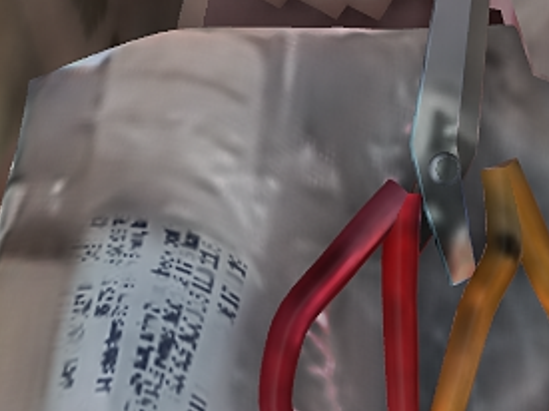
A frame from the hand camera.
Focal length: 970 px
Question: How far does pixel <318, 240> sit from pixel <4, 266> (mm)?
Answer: The distance is about 98 mm.

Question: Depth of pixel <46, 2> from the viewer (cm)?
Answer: Maybe 34.3 cm.

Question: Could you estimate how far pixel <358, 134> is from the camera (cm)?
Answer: 30.3 cm.

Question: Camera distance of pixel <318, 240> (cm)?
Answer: About 30.1 cm.

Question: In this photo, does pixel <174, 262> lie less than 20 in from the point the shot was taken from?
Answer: Yes.

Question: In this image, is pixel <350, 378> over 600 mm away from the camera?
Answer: No.

